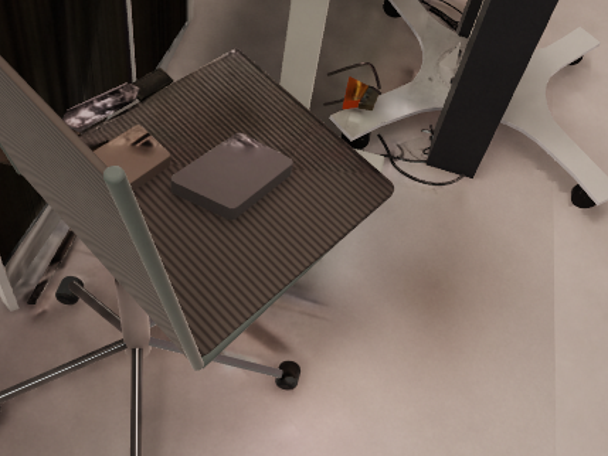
Camera distance of the grey box located at (261, 166), in feet?
~4.1 feet
Say which is more distant from the camera: the spot at (13, 95) or the office chair located at (177, 278).
the office chair located at (177, 278)
How far is the spot at (60, 21) from where the picture was taken, in feet?
~4.6 feet
Can you tell if the spot at (133, 274) is closer to the camera than the spot at (193, 316)? Return a boolean.
true
Does the spot at (295, 111) appear deeper in the image than the spot at (115, 75)? Return a boolean.
false
